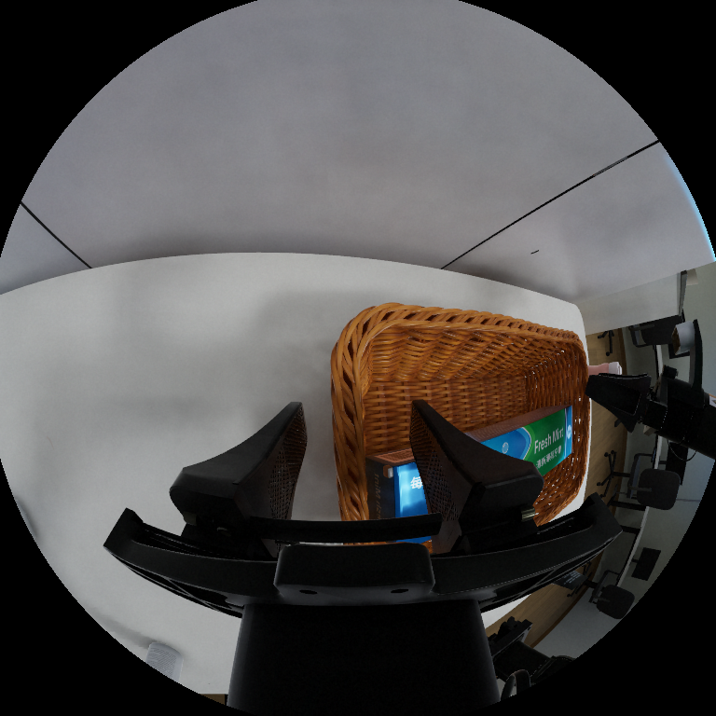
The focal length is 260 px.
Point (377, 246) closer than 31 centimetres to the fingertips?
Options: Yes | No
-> Yes
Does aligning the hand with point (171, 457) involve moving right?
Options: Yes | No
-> No
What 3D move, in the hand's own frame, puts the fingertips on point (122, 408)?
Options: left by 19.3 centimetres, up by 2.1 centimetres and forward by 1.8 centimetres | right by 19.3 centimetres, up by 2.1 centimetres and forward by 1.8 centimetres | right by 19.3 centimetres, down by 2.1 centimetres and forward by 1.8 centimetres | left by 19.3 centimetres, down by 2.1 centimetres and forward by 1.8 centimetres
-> left by 19.3 centimetres, down by 2.1 centimetres and forward by 1.8 centimetres
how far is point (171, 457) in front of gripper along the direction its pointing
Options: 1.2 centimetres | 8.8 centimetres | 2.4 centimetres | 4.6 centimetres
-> 1.2 centimetres
